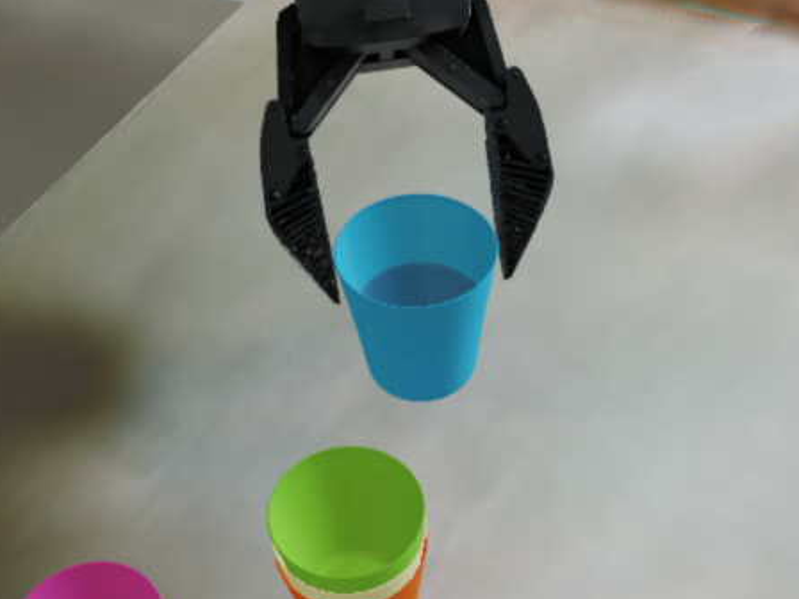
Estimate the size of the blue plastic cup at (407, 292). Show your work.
Actual span ≈ 10.2 cm
Edge pixels: (387, 392), (427, 194)
Span in pixels = √((427 − 387)² + (392 − 194)²) = 202 px
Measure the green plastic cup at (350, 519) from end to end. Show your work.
Actual span ≈ 7.9 cm
Edge pixels: (267, 519), (424, 519)
Span in pixels = 424 − 267 = 157 px
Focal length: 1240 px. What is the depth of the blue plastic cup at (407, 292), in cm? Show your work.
Depth = focal length × actual span ÷ span in pixels = 1240 × 10.2 ÷ 202 = 62.6 cm
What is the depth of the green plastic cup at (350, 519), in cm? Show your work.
Depth = focal length × actual span ÷ span in pixels = 1240 × 7.9 ÷ 157 = 62.4 cm
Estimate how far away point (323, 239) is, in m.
0.58
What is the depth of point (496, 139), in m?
0.58
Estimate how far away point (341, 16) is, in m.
0.57
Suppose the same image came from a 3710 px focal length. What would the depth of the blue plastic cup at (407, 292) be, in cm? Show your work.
Depth = focal length × actual span ÷ span in pixels = 3710 × 10.2 ÷ 202 = 187.3 cm
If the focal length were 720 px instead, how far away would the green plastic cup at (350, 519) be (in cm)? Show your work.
Depth = focal length × actual span ÷ span in pixels = 720 × 7.9 ÷ 157 = 36.2 cm
